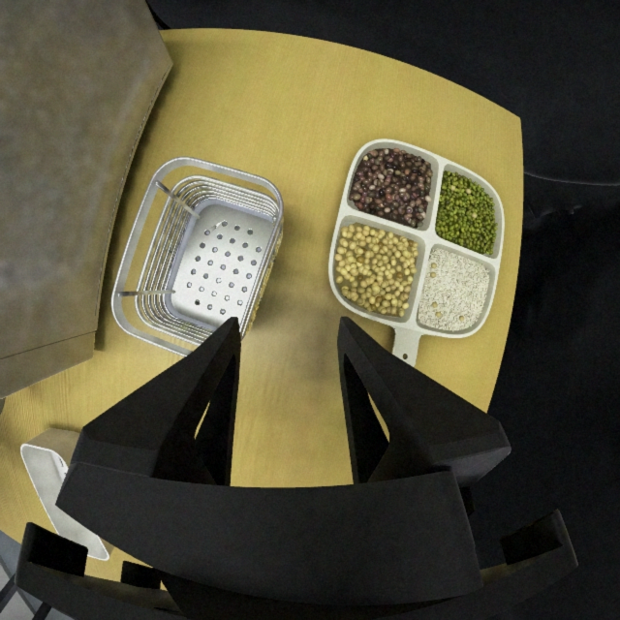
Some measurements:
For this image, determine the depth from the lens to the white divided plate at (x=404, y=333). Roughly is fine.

10 inches

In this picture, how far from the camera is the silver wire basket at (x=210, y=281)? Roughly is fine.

9 inches

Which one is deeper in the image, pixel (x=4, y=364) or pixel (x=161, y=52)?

pixel (x=161, y=52)

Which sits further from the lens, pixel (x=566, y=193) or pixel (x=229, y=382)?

pixel (x=566, y=193)

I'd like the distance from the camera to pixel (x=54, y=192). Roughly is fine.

5 inches

